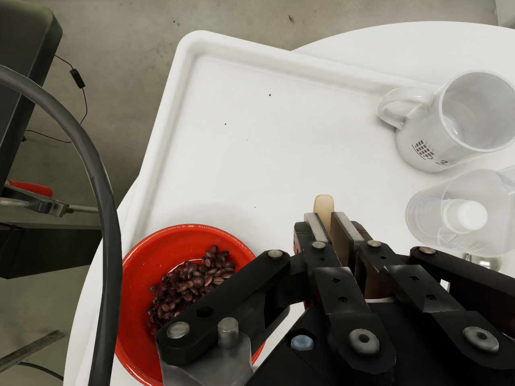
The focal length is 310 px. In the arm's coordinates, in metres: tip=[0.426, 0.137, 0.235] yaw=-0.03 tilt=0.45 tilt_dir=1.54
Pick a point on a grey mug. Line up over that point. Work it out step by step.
Grey mug: pixel (450, 113)
Where the gripper would land: (287, 231)
Error right in the picture ~ 0.200 m
Error up in the picture ~ 0.135 m
Picture right, in the arm's axes = (cos(yaw), sin(yaw)) = (cos(-0.03), sin(-0.03)) = (1.000, -0.030)
Picture up, in the arm's axes = (-sin(yaw), cos(yaw)) = (0.030, 1.000)
Move = error right * picture right + error up * picture up = 0.200 * (1.000, -0.030) + 0.135 * (0.030, 1.000) = (0.204, 0.129) m
Target = tip + move = (0.426, 0.137) + (0.204, 0.129) = (0.630, 0.266) m
Distance to move = sqrt(0.204**2 + 0.129**2) = 0.241 m
Lined up to begin with (within 0.02 m)? 0.241 >= 0.02, so no
